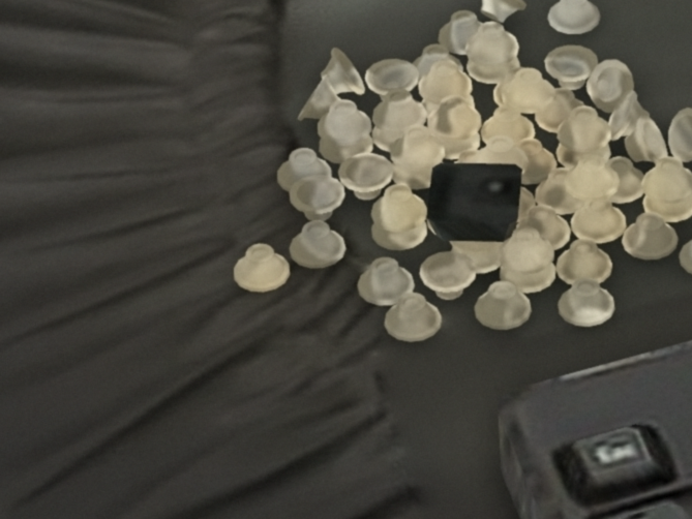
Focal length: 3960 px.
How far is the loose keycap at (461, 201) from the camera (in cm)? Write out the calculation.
Physical size ≈ 1.7 cm
Edges: (428, 200), (519, 203)
Size in the image = sqrt((519 - 428)^2 + (203 - 200)^2) = 91 px
Distance = focal length * physical size / size in the image = 3960 * 1.7 / 91 = 74.0 cm
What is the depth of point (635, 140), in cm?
78.4
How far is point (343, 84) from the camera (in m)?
0.800
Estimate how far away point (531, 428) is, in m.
0.711
